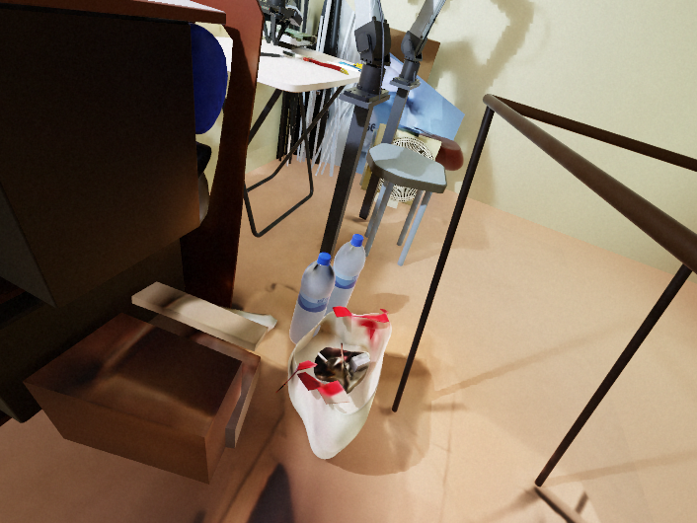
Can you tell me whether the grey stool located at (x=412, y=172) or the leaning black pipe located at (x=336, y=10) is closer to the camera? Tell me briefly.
Pretty sure it's the grey stool.
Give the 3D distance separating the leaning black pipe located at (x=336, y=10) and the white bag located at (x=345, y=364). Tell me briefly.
Looks like 1690 millimeters.
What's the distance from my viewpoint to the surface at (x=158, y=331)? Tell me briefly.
Maybe 622 millimeters.
